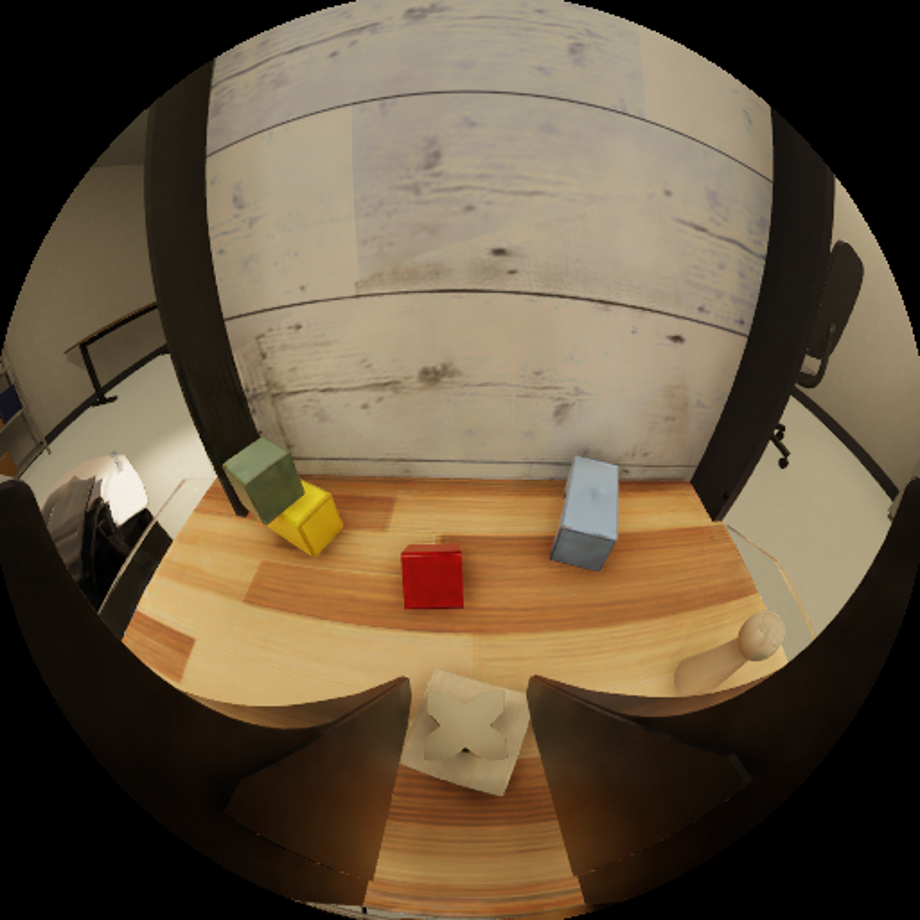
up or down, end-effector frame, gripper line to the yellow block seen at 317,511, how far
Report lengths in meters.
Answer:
up by 0.035 m
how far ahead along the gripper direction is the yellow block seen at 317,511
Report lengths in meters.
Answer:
0.075 m
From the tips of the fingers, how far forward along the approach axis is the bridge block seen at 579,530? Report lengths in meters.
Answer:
0.062 m
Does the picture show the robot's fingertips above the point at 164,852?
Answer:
yes
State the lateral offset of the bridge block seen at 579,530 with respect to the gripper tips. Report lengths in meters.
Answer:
right by 0.054 m
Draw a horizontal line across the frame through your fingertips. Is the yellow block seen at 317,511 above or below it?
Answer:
above
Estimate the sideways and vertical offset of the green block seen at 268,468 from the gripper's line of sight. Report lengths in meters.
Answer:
left by 0.094 m; up by 0.062 m
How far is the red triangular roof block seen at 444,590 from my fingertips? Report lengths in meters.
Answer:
0.056 m
